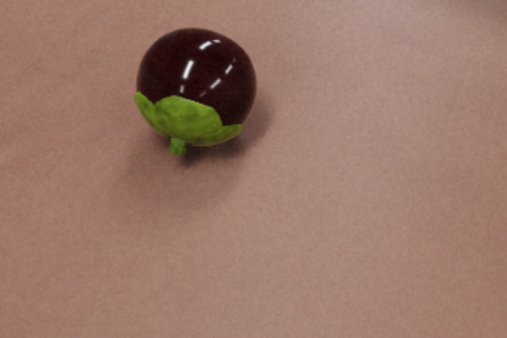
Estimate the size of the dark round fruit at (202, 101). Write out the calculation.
Real size ≈ 5.8 cm
Edge pixels: (168, 33), (223, 142)
Size in pixels = √((223 − 168)² + (142 − 33)²) = 122 px
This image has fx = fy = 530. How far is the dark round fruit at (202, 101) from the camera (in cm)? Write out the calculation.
Distance = focal length × real size ÷ size in pixels = 530 × 5.8 ÷ 122 = 25.2 cm
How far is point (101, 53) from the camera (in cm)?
33.5
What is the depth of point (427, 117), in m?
0.308
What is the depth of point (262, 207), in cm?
25.2
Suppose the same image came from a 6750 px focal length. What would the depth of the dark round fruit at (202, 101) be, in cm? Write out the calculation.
Distance = focal length × real size ÷ size in pixels = 6750 × 5.8 ÷ 122 = 320.9 cm
